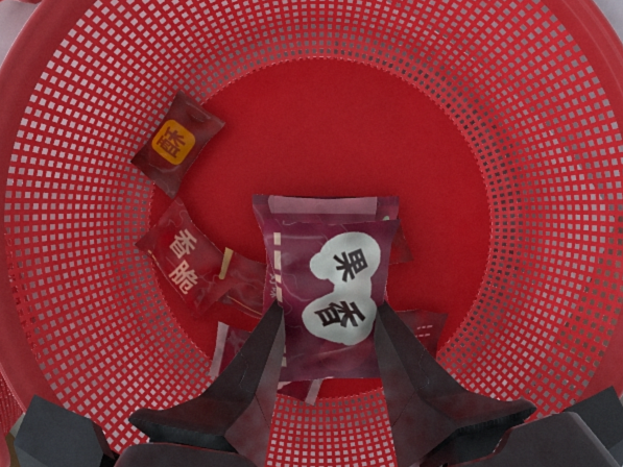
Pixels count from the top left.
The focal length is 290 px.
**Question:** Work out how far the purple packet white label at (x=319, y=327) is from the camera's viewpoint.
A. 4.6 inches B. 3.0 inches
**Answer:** A

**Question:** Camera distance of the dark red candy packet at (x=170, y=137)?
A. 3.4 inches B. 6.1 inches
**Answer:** B

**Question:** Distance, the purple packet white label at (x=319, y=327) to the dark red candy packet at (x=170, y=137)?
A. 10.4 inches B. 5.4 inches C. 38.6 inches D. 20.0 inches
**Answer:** B

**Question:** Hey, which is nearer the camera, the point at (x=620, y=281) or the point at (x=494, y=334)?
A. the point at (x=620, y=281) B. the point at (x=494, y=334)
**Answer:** A

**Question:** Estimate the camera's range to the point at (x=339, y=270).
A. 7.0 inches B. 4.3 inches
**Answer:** B

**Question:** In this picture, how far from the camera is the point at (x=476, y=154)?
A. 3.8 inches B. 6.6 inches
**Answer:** B

